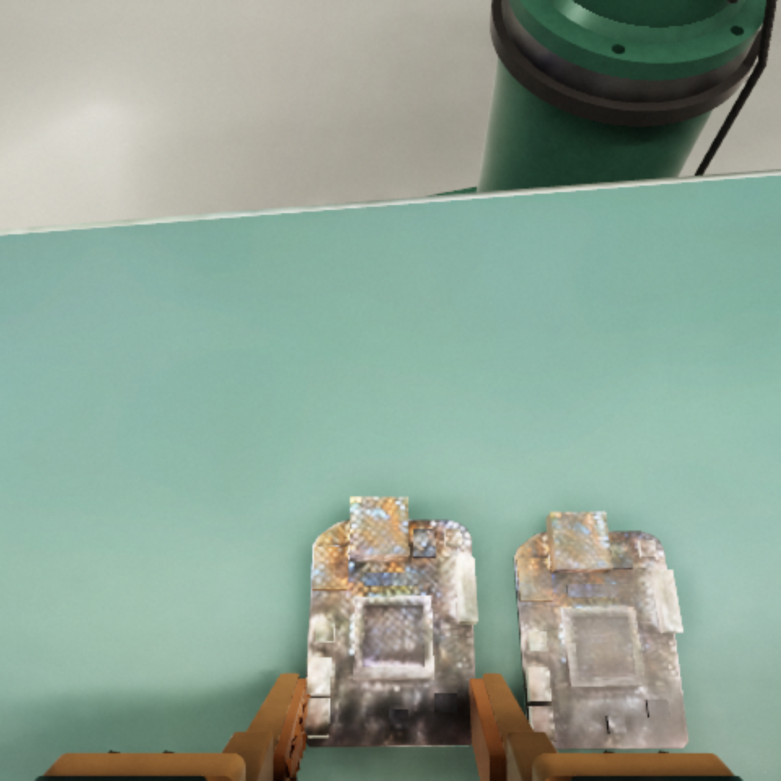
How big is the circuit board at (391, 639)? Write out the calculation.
Actual size ≈ 5.5 cm
Edge pixels: (389, 746), (396, 498)
Size in pixels = √((396 - 389)² + (746 - 498)²) = 248 px
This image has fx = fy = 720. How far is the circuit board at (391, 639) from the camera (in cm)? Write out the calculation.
Depth = focal length × actual size / size in pixels = 720 × 5.5 / 248 = 16.0 cm
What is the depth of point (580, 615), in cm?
17.8
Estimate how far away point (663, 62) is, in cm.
33.8
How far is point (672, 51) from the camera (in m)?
0.34
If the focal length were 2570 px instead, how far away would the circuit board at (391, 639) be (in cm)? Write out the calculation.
Depth = focal length × actual size / size in pixels = 2570 × 5.5 / 248 = 57.0 cm
